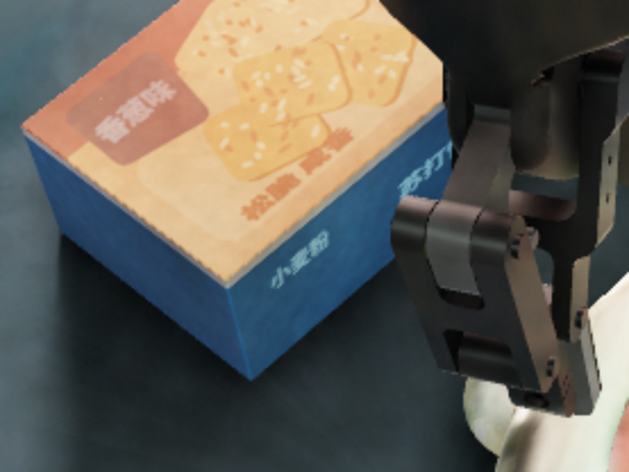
Query: What distance is there between the point at <389, 130> and the point at <1, 445> (cm)?
Result: around 15.4 cm
Query: the depth at the point at <593, 434> (cm)?
Result: around 51.1 cm
Query: Depth of the point at <121, 173> from the viewer (cm)?
Result: around 57.2 cm
Query: Need the farther of the point at <1, 445> and the point at <87, 46> from the camera.
Result: the point at <87, 46>
Query: Measure the point at <121, 173> to the point at <144, 332>, straight line. Answer in cm.
Result: around 6.0 cm
